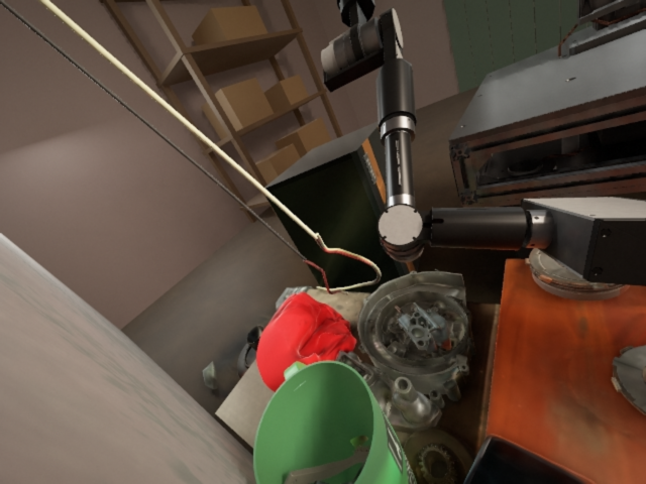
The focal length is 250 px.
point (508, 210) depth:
236 millimetres.
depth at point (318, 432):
315 millimetres.
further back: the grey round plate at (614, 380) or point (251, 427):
Point (251, 427).
